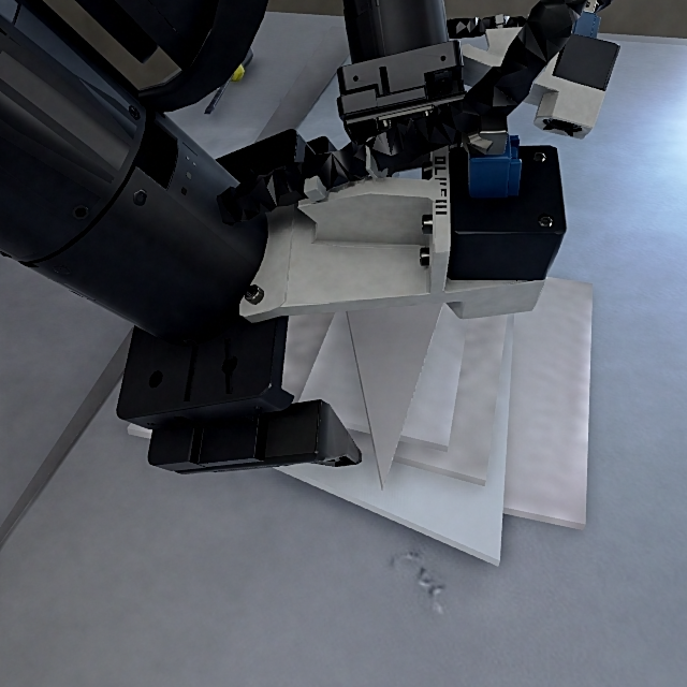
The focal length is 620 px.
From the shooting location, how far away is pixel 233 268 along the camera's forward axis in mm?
183

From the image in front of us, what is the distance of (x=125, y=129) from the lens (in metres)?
0.150

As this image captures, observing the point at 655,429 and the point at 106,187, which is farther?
the point at 655,429

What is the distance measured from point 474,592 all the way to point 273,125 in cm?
55.8

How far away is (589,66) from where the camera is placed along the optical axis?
1.085 ft

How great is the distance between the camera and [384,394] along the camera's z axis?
11.47 inches

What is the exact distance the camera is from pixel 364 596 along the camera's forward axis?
0.235 m

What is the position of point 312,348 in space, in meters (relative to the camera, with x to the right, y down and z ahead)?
(-0.016, 0.003, 0.330)

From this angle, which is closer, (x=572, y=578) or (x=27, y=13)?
(x=27, y=13)

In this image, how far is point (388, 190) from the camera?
16.7 cm

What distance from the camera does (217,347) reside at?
7.66 inches

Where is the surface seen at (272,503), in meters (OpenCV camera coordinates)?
(-0.031, 0.069, 0.267)

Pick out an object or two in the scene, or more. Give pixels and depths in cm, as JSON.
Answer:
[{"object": "offcut", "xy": [405, 341], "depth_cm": 32.2}]

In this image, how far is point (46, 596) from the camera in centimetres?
23.2

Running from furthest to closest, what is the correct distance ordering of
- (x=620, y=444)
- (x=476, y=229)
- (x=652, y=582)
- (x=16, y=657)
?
(x=620, y=444)
(x=652, y=582)
(x=16, y=657)
(x=476, y=229)

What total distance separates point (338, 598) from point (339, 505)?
1.67 inches

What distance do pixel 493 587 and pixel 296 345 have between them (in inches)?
6.09

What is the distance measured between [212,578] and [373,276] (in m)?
0.137
